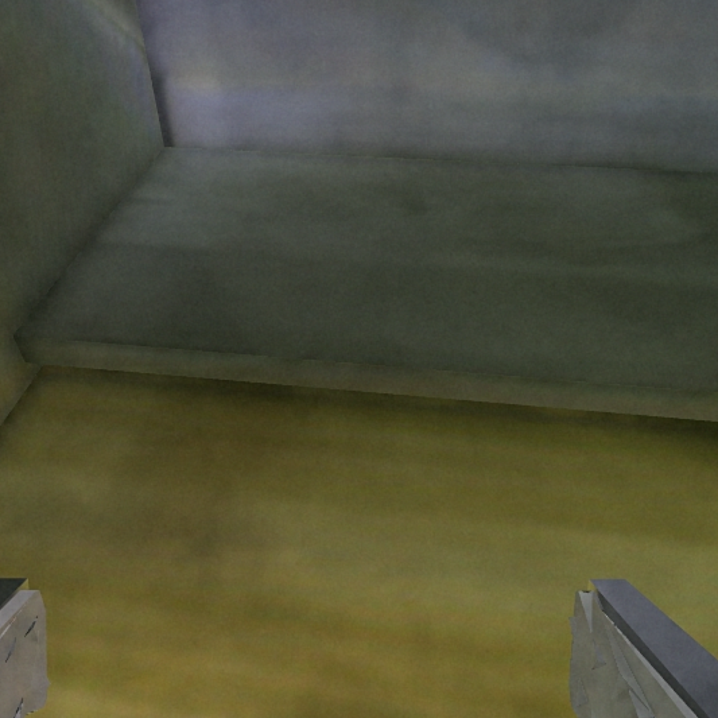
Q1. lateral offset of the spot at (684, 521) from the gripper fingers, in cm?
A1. Should be 9.7 cm right.

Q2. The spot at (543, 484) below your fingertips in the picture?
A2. No.

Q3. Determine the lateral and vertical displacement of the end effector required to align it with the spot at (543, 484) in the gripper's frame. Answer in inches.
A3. The gripper should go 2.5 in right and 0.5 in down.

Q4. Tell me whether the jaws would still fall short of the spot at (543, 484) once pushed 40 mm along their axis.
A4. Yes.

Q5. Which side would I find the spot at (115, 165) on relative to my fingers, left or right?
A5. I'd say left.

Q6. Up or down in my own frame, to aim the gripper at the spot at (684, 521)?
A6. In the gripper frame, pointing straight at the spot at (684, 521) requires the gripper to move down.

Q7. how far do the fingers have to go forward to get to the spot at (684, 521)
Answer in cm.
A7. Approx. 8.4 cm.

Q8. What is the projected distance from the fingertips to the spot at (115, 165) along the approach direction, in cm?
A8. About 18.2 cm.

